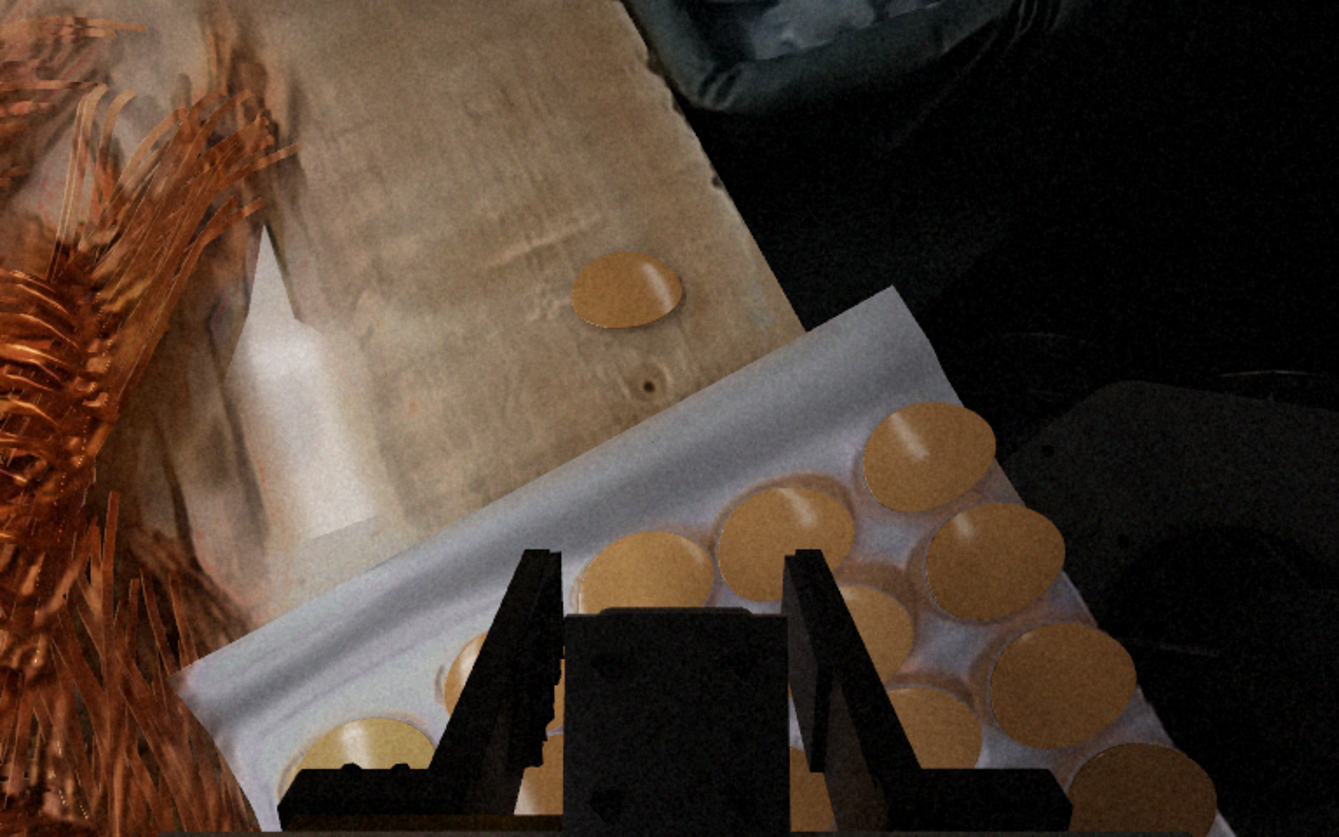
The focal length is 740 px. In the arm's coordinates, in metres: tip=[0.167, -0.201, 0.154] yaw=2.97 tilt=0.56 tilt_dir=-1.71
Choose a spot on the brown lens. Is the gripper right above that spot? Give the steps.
Brown lens: pixel (1053, 687)
Where the gripper would land: (676, 599)
Error right in the image ≈ 0.125 m
Error up in the image ≈ -0.028 m
Image right, in the arm's axes = (cos(yaw), sin(yaw)) = (cos(2.97), sin(2.97)) = (-0.985, 0.171)
Image up, in the arm's axes = (-sin(yaw), cos(yaw)) = (-0.171, -0.985)
Move = error right · image right + error up · image up = 0.125 · (-0.985, 0.171) + (-0.028) · (-0.171, -0.985) = (-0.118, 0.049) m
Target = tip + move = (0.167, -0.201) + (-0.118, 0.049) = (0.049, -0.152) m
Length of the move = √((-0.118)² + 0.049²) = 0.128 m
Lined up (within 0.02 m)? 0.128 ≥ 0.02, so no
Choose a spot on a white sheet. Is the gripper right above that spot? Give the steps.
White sheet: pixel (302, 660)
Where the gripper would land: (676, 599)
Error right in the image ≈ -0.124 m
Error up in the image ≈ -0.020 m
Image right, in the arm's axes = (cos(yaw), sin(yaw)) = (cos(2.97), sin(2.97)) = (-0.985, 0.171)
Image up, in the arm's axes = (-sin(yaw), cos(yaw)) = (-0.171, -0.985)
Move = error right · image right + error up · image up = -0.124 · (-0.985, 0.171) + (-0.020) · (-0.171, -0.985) = (0.126, -0.002) m
Target = tip + move = (0.167, -0.201) + (0.126, -0.002) = (0.293, -0.203) m
Length of the move = √(0.126² + (-0.002)²) = 0.126 m
Lined up (within 0.02 m)? 0.126 ≥ 0.02, so no
